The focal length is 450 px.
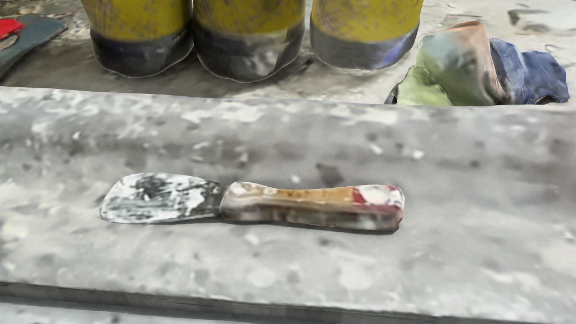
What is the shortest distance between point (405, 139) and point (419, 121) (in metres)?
0.019

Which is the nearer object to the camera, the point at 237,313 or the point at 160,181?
the point at 237,313

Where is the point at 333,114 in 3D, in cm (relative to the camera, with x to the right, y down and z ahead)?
(3.3, -3.5, 32.7)

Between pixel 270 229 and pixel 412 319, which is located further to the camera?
pixel 270 229

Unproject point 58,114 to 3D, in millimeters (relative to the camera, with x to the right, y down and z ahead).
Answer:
(-172, -36, 336)

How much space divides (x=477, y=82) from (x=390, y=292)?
0.666ft

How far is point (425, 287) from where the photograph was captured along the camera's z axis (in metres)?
0.247

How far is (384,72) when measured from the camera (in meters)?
0.419

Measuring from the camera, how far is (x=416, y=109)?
1.072ft

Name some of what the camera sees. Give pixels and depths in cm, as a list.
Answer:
- small scraper (364, 202): 27.5 cm

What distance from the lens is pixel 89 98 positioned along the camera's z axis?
0.345 metres

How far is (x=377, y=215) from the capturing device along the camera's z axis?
0.271 meters

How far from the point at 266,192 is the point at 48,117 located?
0.588 ft

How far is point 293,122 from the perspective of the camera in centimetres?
32.4

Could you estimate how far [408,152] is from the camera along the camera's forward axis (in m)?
0.307

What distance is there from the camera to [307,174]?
308 millimetres

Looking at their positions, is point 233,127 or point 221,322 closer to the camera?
point 221,322

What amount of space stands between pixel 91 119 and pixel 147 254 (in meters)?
0.125
